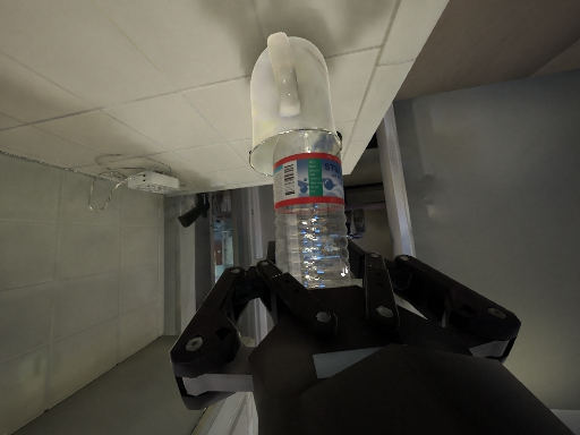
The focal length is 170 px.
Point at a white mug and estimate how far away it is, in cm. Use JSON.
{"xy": [276, 70], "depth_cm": 9.9}
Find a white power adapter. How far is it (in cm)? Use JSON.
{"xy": [151, 179], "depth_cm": 36.8}
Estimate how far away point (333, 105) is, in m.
0.240
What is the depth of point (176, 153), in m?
0.329
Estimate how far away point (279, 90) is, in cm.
10.4
